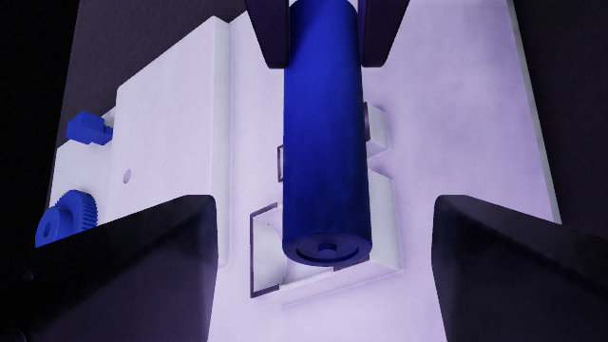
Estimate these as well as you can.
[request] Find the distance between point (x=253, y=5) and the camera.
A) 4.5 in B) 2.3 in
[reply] A)
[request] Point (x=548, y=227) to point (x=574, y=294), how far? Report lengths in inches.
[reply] 0.7 in
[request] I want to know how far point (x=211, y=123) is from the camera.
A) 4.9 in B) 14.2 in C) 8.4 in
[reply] B)
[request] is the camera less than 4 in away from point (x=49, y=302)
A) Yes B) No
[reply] A)
